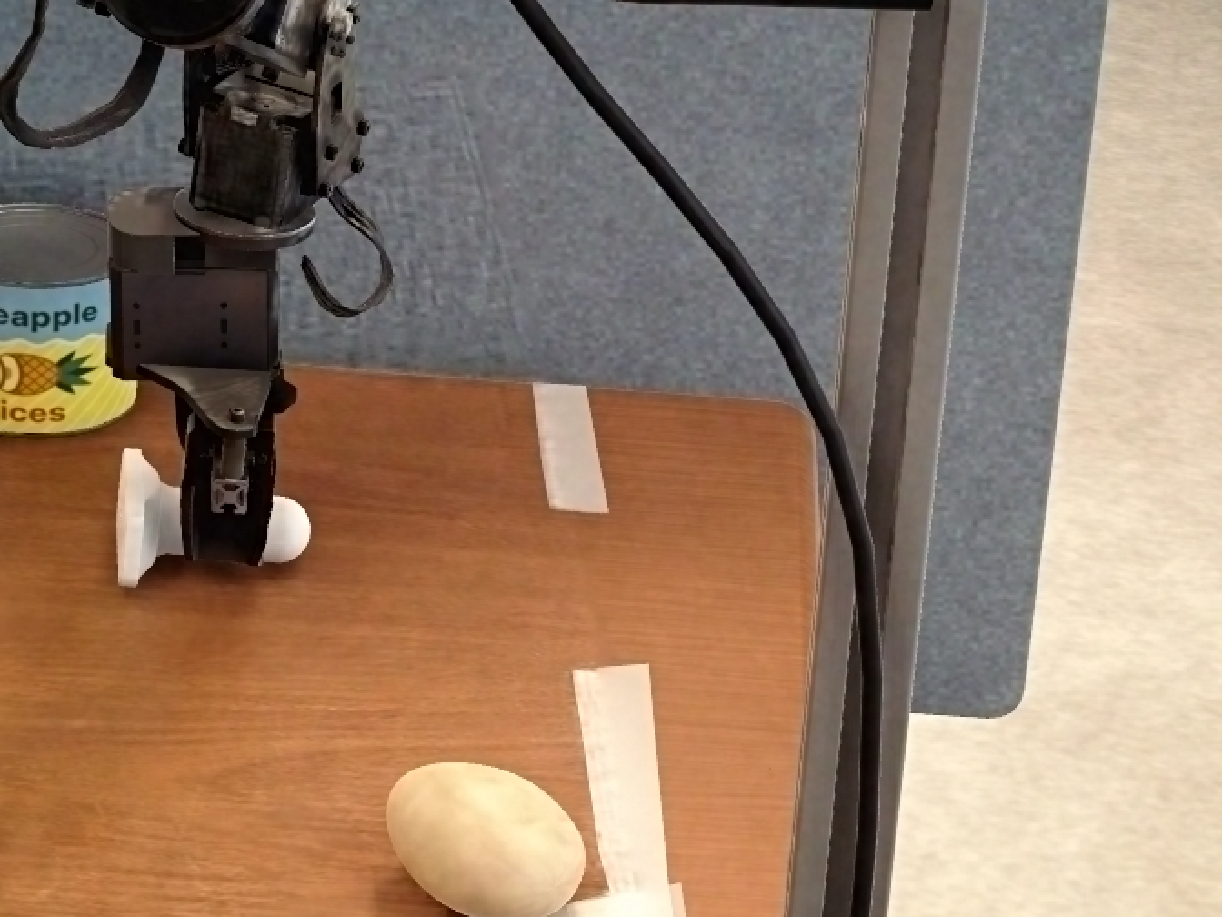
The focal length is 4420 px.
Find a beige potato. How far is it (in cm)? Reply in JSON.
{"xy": [459, 854], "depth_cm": 110.5}
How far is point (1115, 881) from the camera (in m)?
2.479
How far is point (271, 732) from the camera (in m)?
1.203
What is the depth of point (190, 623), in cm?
125.7
